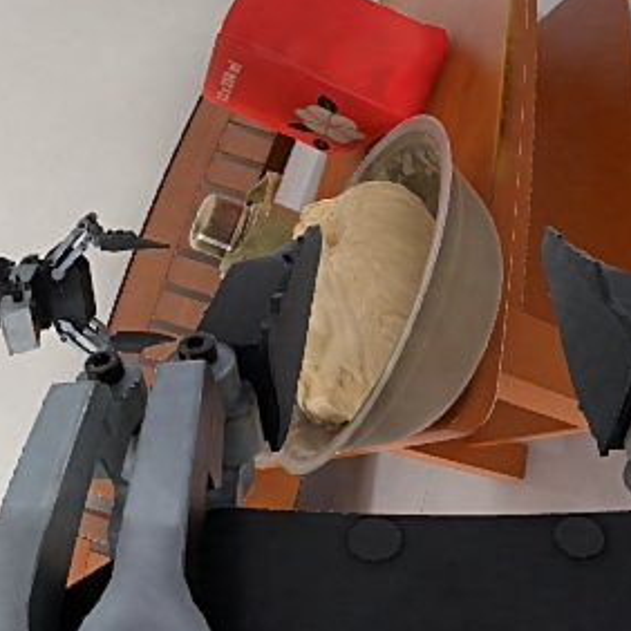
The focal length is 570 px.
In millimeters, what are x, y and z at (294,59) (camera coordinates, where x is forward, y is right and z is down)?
(596, -30, -287)

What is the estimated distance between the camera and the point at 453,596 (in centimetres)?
4.3

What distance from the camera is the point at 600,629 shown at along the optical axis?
3.8 cm

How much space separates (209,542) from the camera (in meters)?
0.050

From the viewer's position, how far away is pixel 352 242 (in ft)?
1.238

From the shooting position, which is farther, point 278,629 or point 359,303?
point 359,303

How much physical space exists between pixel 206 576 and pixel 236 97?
30.61 inches

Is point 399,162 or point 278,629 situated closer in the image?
point 278,629

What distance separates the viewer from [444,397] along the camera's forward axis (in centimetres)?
33.1

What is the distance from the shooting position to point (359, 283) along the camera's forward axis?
0.363 m

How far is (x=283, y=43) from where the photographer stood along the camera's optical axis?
59.0 centimetres

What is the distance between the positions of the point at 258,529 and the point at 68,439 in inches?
0.85

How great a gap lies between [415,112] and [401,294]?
36.3 cm

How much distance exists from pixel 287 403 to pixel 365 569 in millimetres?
48

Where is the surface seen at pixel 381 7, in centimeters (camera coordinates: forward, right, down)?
(60.7, 6.8, -36.7)

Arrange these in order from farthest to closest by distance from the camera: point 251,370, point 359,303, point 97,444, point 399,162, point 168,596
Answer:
point 399,162 > point 359,303 > point 251,370 > point 97,444 > point 168,596

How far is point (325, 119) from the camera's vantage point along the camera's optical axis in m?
0.708
